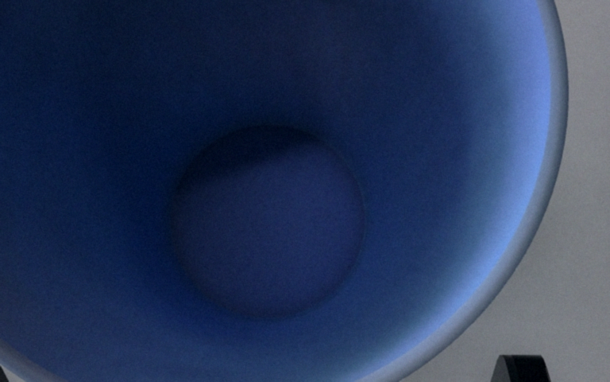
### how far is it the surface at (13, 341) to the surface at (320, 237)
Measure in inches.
4.2

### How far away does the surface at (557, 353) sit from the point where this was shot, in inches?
7.0

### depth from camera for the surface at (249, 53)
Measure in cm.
15.3

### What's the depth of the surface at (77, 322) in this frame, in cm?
9.9

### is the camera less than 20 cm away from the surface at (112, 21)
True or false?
True

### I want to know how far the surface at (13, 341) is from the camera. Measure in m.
0.078

